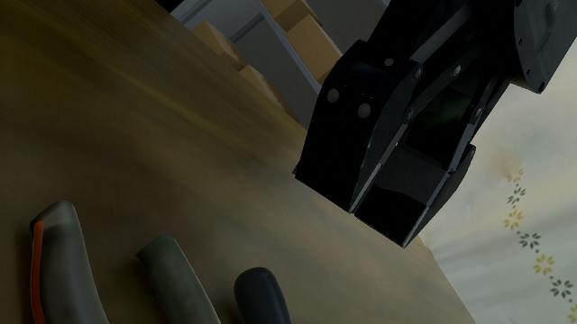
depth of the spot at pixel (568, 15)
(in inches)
around 10.0 in
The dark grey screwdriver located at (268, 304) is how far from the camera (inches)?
around 10.7 in
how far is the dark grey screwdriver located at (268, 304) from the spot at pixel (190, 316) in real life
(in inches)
around 2.2 in
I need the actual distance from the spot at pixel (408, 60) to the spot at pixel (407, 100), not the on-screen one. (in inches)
around 0.5 in
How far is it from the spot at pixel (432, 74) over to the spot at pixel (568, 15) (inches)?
around 3.0 in
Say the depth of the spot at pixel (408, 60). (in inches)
around 8.2 in
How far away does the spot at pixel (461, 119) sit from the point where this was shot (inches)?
around 10.3 in
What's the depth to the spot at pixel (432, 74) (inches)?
around 8.7 in
